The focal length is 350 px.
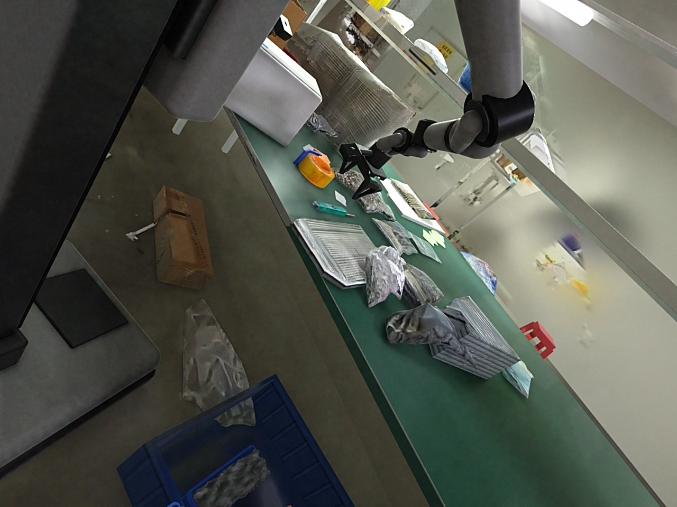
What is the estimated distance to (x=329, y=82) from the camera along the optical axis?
152.3 centimetres

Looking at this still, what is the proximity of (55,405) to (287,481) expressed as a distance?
74.8cm

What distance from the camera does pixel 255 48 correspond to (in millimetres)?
485

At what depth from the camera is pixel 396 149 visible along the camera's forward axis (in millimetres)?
827

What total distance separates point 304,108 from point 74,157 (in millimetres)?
678

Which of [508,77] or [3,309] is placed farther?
[3,309]

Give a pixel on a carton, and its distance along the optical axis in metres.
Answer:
[181,254], 1.364 metres

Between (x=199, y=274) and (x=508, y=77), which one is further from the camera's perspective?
(x=199, y=274)

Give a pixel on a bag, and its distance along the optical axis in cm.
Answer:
[390, 267], 80.5 cm

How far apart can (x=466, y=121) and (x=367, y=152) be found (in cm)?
37.1

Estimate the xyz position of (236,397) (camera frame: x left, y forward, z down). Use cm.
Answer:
(30.8, 104.8, 43.3)

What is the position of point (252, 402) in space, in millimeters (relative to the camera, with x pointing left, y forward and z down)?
(305, 1228, 526)

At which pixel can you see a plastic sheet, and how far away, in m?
(221, 364), 1.234 m

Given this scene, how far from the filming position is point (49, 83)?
1.195 feet

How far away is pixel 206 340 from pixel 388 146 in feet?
3.190

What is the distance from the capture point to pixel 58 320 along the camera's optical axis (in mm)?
835

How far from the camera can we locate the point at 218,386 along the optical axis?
3.855ft

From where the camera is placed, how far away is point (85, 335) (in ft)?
2.806

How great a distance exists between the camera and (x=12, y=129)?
0.397 m

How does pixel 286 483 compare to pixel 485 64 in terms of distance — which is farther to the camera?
pixel 286 483
